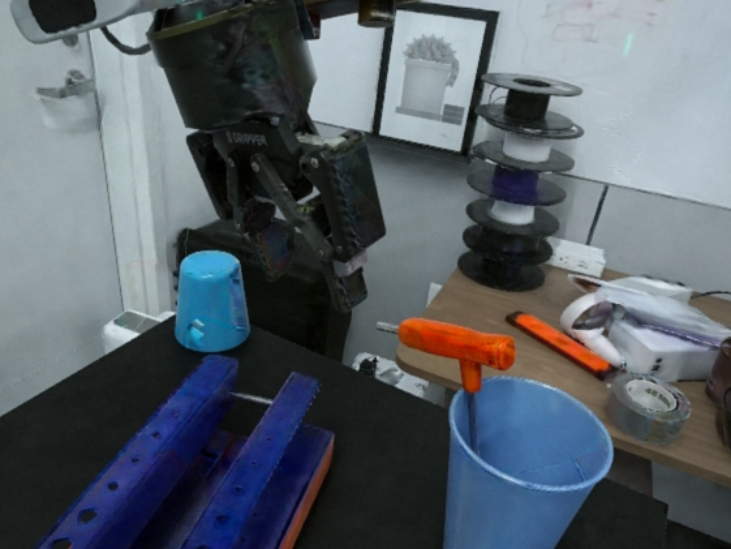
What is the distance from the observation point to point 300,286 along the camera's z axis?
1541 mm

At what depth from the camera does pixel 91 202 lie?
1541mm

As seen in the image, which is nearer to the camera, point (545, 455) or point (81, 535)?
point (81, 535)

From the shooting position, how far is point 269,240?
15.04 inches

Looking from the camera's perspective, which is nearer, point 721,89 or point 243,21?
point 243,21

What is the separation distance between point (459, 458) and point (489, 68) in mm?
1229

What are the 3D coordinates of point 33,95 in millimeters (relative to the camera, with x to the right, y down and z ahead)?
(-757, -406, 1305)

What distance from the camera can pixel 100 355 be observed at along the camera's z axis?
1.728m

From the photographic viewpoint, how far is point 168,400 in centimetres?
39.4

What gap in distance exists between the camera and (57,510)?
0.400 metres

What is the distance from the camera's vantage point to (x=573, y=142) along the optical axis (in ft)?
4.485

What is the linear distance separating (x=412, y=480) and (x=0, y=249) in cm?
126.5

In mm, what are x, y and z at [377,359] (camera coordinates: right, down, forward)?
(28, 212, 1445)

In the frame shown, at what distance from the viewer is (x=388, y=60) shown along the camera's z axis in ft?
4.723

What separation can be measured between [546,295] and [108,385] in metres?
0.980

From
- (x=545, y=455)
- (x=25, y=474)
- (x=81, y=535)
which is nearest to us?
(x=81, y=535)

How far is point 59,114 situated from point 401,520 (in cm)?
134.7
